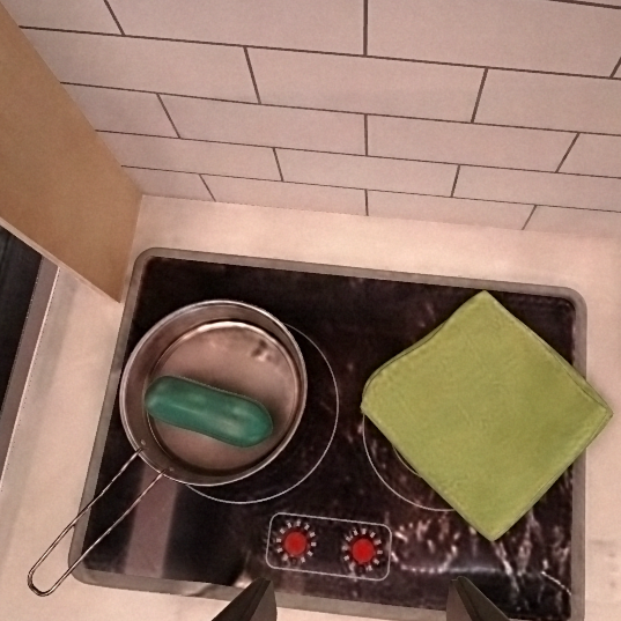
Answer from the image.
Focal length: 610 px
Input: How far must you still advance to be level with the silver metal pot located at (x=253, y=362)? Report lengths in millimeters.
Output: 218
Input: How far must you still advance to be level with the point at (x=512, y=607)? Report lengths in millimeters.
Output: 117
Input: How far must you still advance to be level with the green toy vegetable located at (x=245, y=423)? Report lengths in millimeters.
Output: 171
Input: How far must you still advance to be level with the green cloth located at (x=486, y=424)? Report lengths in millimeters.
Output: 185
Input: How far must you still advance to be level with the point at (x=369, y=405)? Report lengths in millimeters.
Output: 194
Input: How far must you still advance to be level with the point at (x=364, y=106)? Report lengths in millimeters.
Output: 222
